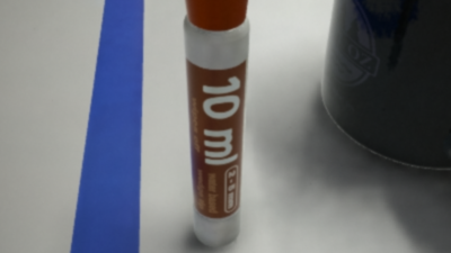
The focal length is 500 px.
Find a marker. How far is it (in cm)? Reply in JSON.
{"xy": [206, 60], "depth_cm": 12.6}
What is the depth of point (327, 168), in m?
0.214
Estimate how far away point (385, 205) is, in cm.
20.1
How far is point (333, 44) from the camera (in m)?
0.219
